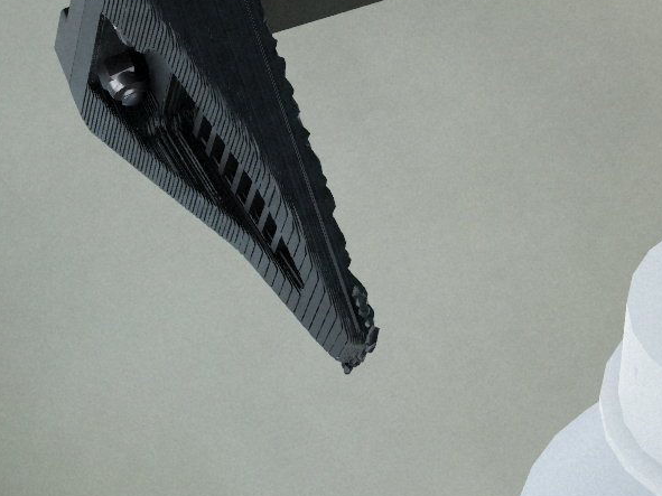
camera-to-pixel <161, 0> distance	21.2 inches.
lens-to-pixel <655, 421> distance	17.1 inches.
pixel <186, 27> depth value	21.3 inches.
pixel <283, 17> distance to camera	23.9 inches.
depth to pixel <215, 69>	21.3 inches.
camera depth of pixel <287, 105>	21.4 inches.
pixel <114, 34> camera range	22.3 inches.
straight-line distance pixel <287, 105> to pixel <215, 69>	0.5 inches.
